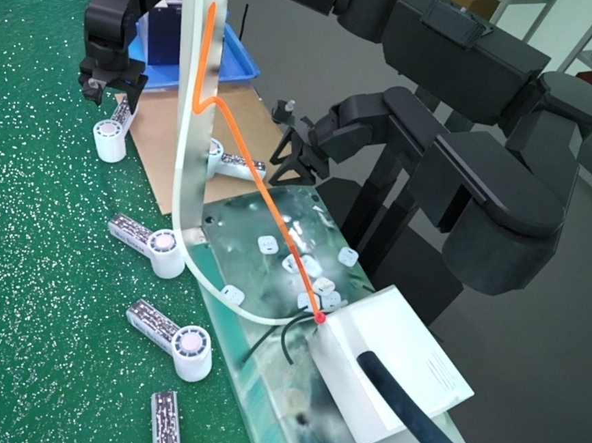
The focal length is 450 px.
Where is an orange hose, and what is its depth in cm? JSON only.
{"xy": [199, 74], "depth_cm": 47.3}
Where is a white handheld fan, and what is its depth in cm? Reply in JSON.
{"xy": [154, 250], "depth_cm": 69.0}
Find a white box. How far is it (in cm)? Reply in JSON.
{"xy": [403, 375], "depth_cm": 58.9}
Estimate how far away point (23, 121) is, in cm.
89.8
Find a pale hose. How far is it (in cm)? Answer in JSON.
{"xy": [195, 44], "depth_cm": 50.6}
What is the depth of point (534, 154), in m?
0.58
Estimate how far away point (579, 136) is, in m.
0.66
